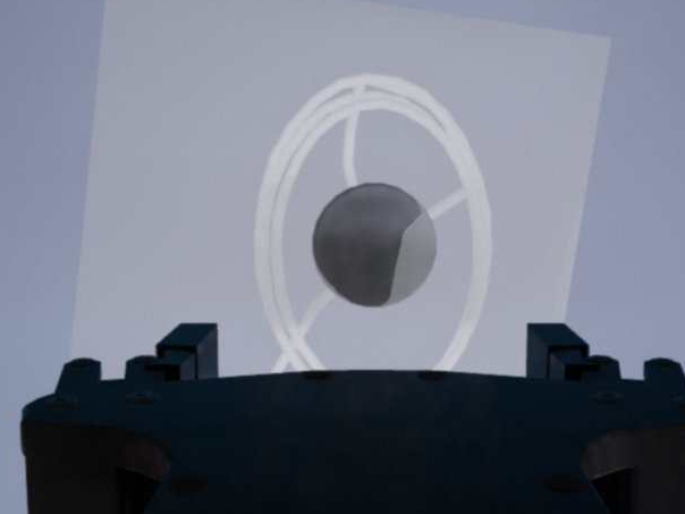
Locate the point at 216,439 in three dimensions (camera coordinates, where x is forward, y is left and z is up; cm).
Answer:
(10.9, 1.4, -2.0)

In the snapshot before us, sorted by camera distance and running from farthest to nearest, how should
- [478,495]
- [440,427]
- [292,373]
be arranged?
[292,373] → [440,427] → [478,495]

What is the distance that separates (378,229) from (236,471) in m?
0.125

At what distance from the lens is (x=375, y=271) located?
220mm

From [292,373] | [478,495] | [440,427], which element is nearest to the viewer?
[478,495]

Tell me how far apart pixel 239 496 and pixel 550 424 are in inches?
1.58

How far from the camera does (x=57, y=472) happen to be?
4.56 inches

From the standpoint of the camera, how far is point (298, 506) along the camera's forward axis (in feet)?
0.293

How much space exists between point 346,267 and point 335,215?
12mm

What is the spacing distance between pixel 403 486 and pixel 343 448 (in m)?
0.013

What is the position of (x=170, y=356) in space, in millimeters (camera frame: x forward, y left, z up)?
(164, 29, -17)

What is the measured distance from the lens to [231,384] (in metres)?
0.133

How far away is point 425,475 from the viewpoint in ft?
0.318

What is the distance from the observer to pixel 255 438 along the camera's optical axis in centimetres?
10.9

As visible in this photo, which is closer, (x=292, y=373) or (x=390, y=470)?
(x=390, y=470)

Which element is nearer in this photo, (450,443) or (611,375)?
(450,443)

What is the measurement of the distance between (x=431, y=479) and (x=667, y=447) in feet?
0.111

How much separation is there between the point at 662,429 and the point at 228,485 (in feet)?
0.169

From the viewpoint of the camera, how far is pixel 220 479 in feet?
0.316

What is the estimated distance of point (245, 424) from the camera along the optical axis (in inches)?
4.48

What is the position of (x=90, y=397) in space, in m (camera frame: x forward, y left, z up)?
(0.126, 0.033, -0.018)

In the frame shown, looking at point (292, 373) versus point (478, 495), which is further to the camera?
point (292, 373)

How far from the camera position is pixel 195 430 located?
112 mm
